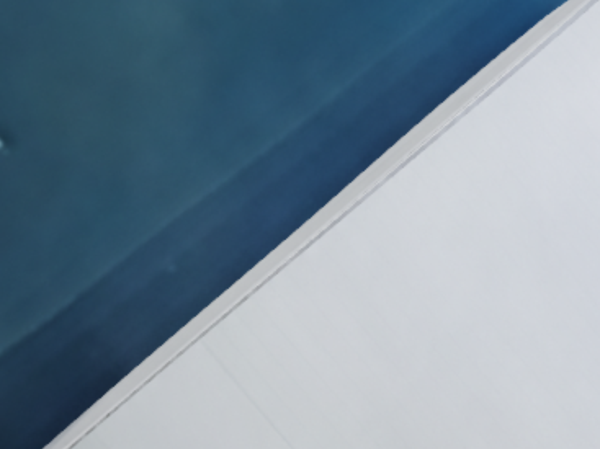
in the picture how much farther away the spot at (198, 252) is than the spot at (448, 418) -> around 69 mm
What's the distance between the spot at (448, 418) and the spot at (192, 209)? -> around 142 mm
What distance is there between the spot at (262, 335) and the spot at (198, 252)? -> around 89 mm
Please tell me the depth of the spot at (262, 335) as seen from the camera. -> around 370 mm
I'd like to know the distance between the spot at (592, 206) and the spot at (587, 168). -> around 15 mm
